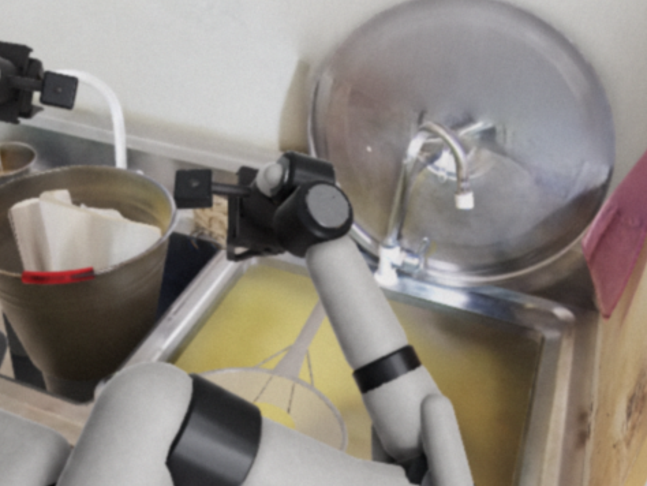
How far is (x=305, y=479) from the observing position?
0.56 metres

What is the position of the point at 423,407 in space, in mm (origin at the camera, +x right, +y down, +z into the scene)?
(88, 145, 663)

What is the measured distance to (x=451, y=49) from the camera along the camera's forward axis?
42.12 inches

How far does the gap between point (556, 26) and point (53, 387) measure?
3.160ft

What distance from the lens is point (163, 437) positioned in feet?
1.68

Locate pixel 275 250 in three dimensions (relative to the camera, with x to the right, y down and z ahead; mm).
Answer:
(-56, 9, 852)

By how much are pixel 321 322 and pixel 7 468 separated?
25.65 inches

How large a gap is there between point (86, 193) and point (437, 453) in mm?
853

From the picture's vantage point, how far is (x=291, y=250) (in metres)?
0.73

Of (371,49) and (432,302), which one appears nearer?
(371,49)

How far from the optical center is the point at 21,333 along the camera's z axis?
1132mm

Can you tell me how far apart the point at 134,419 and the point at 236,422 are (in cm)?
7.5

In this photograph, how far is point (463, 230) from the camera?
1.18 metres

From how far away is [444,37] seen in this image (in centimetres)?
106.7

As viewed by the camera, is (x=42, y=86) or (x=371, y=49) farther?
(x=371, y=49)

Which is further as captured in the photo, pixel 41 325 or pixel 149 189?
pixel 149 189

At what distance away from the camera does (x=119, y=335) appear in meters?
1.14
